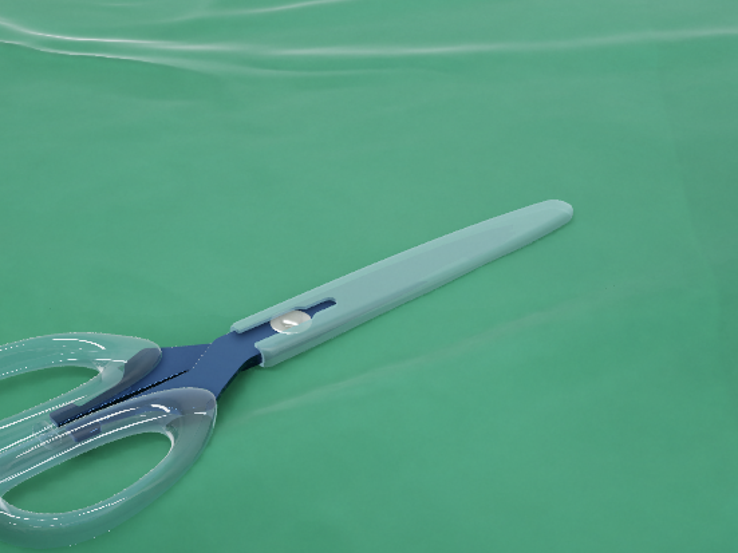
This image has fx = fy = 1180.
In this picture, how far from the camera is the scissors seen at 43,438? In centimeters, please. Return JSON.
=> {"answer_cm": 24.3}
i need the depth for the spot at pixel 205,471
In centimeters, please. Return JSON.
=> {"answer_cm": 24.1}
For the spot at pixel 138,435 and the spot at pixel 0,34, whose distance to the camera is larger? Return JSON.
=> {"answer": "spot at pixel 0,34"}
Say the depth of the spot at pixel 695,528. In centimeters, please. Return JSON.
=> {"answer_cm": 23.3}
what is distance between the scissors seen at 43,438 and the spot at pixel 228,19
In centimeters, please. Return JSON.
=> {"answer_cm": 25.3}
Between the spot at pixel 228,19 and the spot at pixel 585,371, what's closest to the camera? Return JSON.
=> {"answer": "spot at pixel 585,371"}
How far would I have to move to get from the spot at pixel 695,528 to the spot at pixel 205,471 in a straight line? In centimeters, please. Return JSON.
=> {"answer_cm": 10.0}
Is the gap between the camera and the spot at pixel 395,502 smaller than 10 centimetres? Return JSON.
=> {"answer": false}
